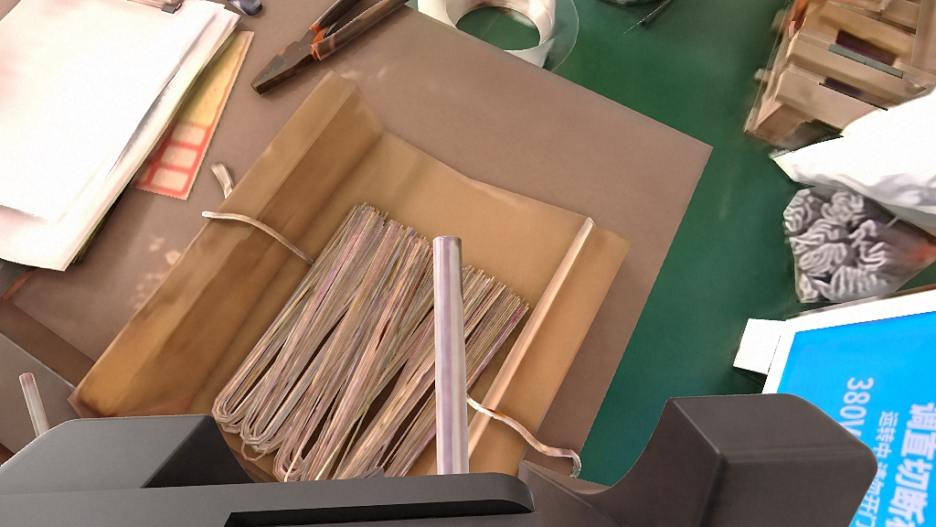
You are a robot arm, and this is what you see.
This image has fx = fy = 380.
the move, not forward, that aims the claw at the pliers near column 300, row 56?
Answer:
Just 14.6 centimeters to the left and 18.5 centimeters up.
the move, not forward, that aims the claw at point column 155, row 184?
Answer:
Just 26.6 centimeters to the left and 7.1 centimeters up.
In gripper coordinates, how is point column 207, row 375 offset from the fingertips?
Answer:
In the end effector's frame, the offset from the fingertips to point column 207, row 375 is 18.9 centimeters to the left, 5.8 centimeters down and 14.5 centimeters forward.
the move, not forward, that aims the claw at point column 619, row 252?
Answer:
11.8 centimeters to the right and 4.1 centimeters up, then it's aligned.
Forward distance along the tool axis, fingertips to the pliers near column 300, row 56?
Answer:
I'd say 33.2 centimeters.
